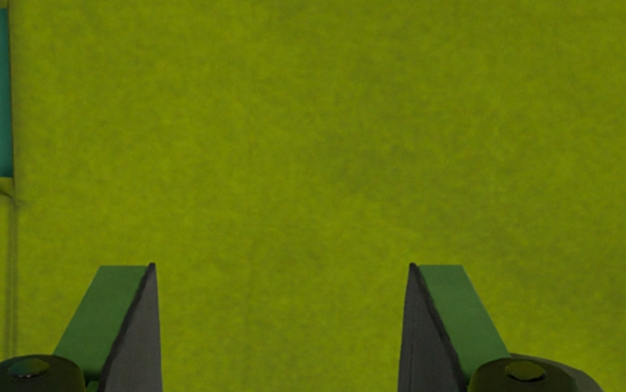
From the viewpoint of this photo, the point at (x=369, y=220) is 0.287 m away.
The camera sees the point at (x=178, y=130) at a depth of 0.279 m.
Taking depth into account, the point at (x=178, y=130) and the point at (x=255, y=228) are 0.038 m apart.
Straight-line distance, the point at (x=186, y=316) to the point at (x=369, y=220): 0.064 m.
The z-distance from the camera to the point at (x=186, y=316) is 0.295 m.
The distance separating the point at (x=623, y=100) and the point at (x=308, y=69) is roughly 0.092 m.
